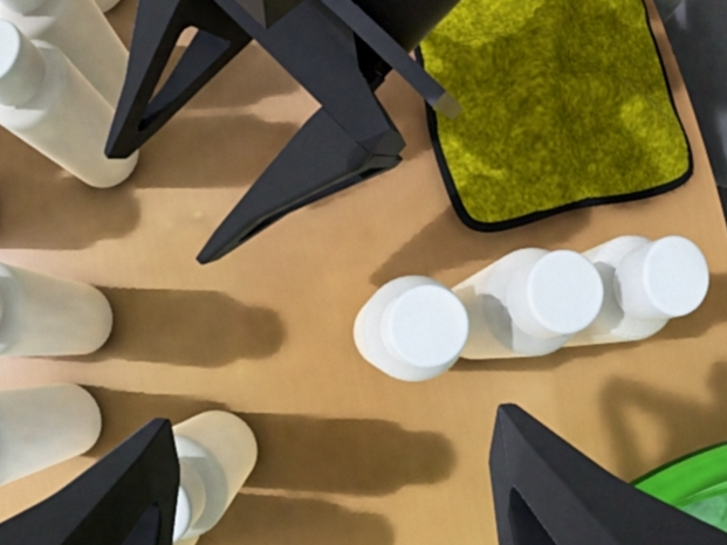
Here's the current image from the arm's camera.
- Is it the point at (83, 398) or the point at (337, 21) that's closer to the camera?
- The closer one is the point at (337, 21).
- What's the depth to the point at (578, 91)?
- Around 31.6 centimeters.
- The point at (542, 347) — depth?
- I'd say 22.0 centimeters.
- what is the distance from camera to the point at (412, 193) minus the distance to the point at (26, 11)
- The point at (412, 193) sits 11.4 centimeters further back.
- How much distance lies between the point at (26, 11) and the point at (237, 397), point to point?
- Best guess: 20.1 centimeters.
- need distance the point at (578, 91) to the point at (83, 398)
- Best guess: 29.0 centimeters.
